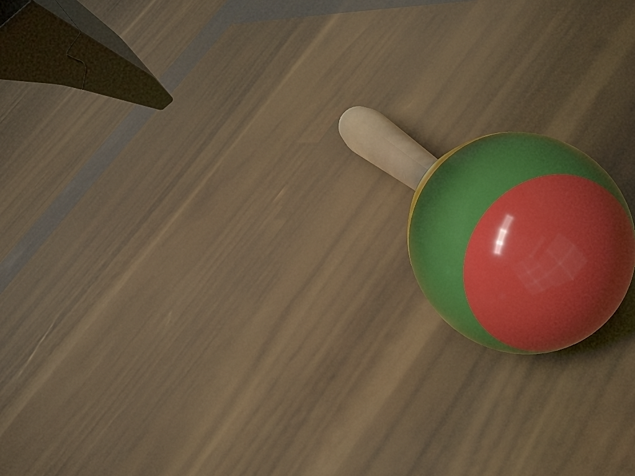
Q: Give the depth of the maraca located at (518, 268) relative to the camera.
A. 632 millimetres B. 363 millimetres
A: B.
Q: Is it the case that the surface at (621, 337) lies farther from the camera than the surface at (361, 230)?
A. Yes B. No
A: B.
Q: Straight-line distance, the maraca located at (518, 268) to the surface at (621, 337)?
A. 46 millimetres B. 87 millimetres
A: A.
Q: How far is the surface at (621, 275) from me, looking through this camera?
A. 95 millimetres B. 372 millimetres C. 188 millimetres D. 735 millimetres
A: B.
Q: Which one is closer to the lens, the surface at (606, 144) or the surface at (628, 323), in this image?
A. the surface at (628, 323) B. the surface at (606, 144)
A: A.
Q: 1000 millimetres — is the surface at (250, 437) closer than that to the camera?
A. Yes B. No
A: A.
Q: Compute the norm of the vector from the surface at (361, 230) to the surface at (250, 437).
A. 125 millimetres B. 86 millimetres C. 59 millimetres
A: B.
